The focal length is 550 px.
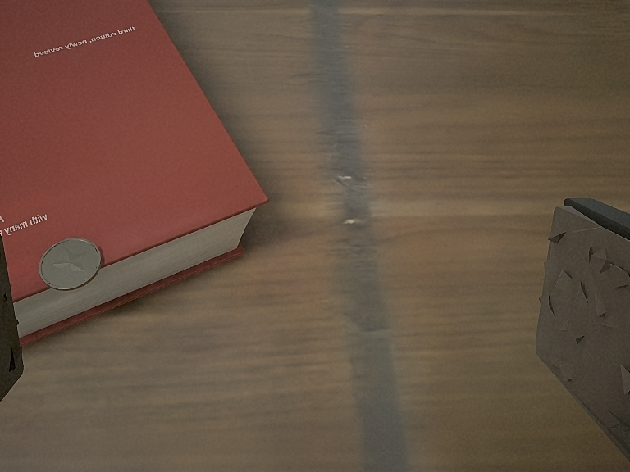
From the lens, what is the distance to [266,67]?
13.92 inches

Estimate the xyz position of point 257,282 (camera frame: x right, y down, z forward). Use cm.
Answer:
(-2.8, 2.2, 26.9)

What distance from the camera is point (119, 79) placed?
0.29 metres

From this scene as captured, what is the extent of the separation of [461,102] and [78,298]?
0.808ft

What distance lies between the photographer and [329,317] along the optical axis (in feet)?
0.85

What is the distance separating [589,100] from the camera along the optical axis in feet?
1.15

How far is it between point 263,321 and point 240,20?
0.735 feet

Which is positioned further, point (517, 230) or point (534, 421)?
point (517, 230)

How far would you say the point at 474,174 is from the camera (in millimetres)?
313

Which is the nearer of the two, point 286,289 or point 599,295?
point 599,295

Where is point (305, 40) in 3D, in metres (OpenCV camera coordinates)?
(-0.006, -0.131, 0.370)

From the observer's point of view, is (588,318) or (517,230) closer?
(588,318)

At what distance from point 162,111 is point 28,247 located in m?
0.09

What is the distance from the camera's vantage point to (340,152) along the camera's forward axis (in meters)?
0.32

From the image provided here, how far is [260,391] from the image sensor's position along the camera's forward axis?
0.786 ft

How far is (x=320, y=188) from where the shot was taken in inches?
11.90

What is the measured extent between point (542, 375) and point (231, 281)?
0.15 m
